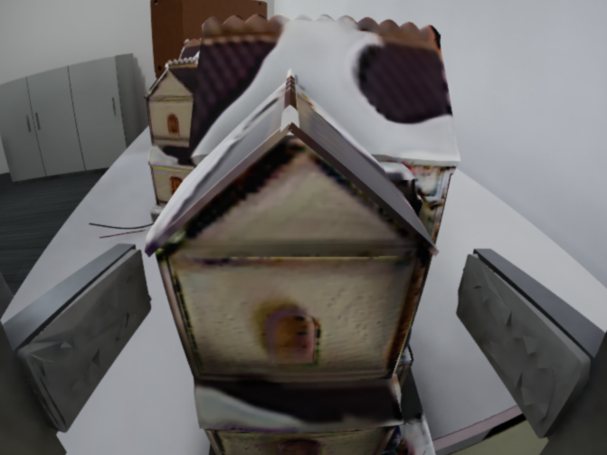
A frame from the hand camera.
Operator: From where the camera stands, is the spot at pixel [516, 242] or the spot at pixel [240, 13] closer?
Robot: The spot at pixel [516, 242]
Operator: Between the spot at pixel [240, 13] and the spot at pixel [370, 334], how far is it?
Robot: Around 379 mm
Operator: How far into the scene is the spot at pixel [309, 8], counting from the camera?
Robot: Around 1299 mm
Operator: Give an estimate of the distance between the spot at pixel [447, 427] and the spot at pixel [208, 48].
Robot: Around 151 mm
